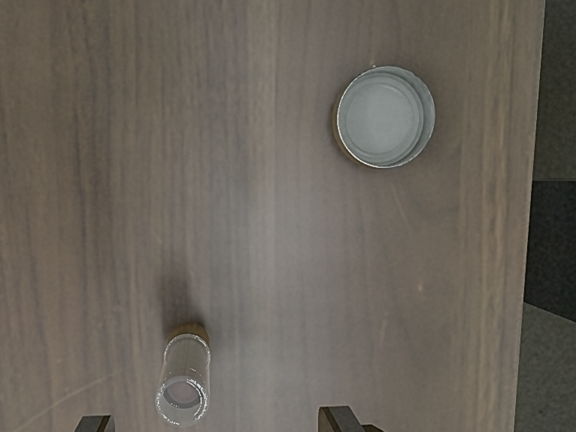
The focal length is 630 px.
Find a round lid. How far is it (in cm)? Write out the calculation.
Location: (363, 119)
Endpoints: (346, 155), (421, 80)
Size in pixels = √((421 - 346)² + (155 - 80)²) = 106 px
Real size ≈ 4.1 cm
Depth = focal length × real size / size in pixels = 630 × 4.1 / 106 = 24.4 cm
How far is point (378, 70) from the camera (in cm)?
24.8
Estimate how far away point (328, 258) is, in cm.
26.5
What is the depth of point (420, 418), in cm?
28.0
